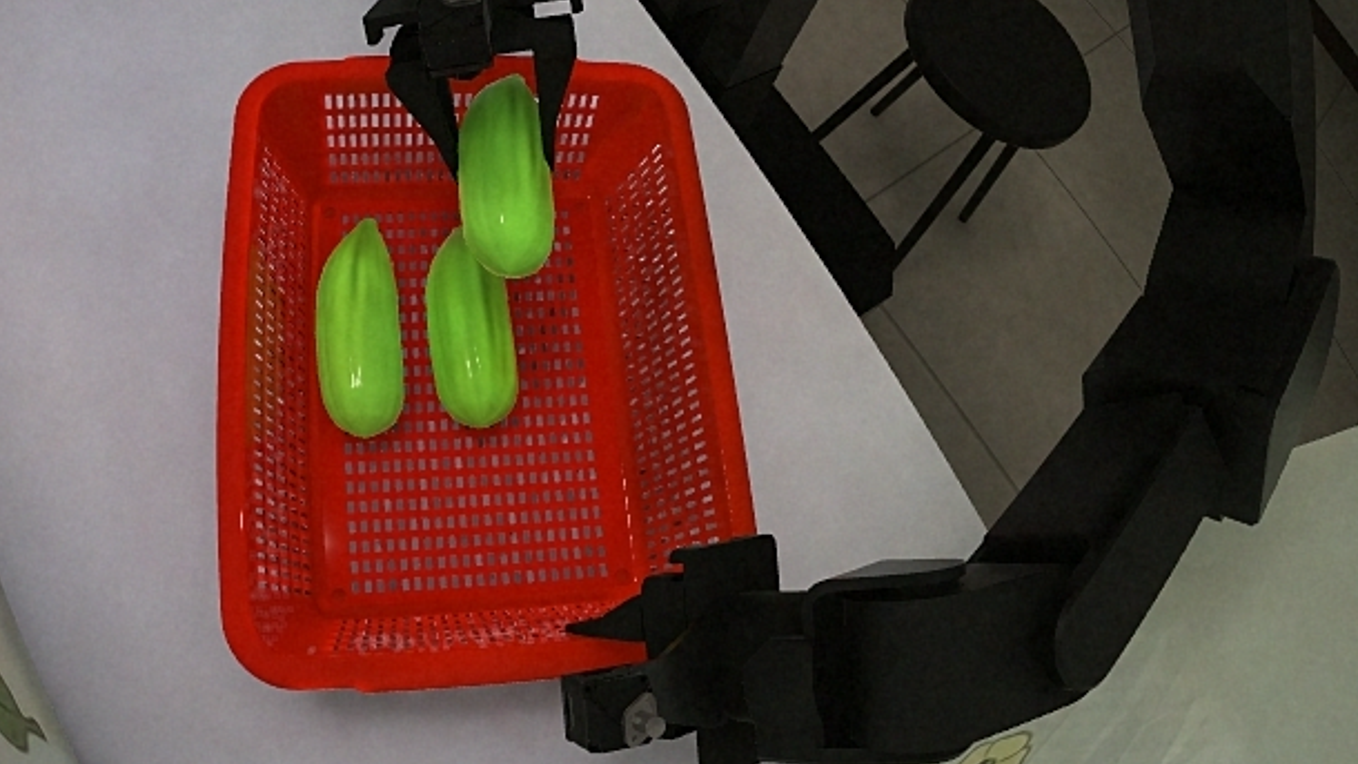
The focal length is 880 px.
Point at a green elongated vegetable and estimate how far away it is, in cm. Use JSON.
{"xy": [370, 404], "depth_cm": 48.0}
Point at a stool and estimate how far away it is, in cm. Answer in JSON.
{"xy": [1000, 59], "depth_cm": 112.9}
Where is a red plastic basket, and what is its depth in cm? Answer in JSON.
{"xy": [624, 123], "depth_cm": 54.5}
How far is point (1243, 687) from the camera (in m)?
0.301
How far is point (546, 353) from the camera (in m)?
0.557
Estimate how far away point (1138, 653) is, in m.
0.398
